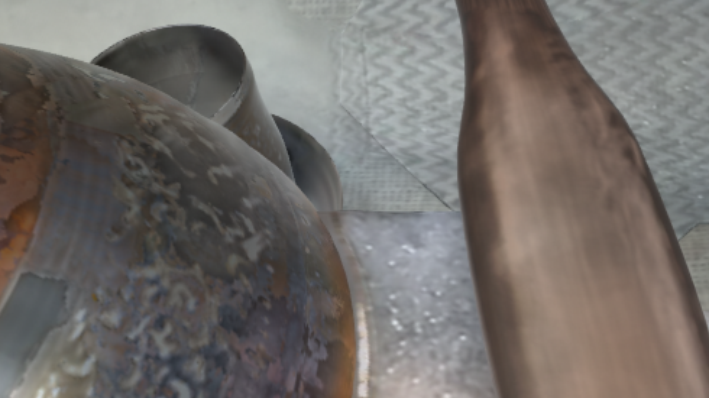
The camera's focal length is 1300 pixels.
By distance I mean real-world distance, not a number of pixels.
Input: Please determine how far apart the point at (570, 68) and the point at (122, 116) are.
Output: The actual distance between the point at (570, 68) and the point at (122, 116) is close to 0.129 metres.
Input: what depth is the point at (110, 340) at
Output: The point at (110, 340) is at a depth of 0.289 metres.
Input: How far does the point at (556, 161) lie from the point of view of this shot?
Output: The point at (556, 161) appears at a camera distance of 0.349 metres.
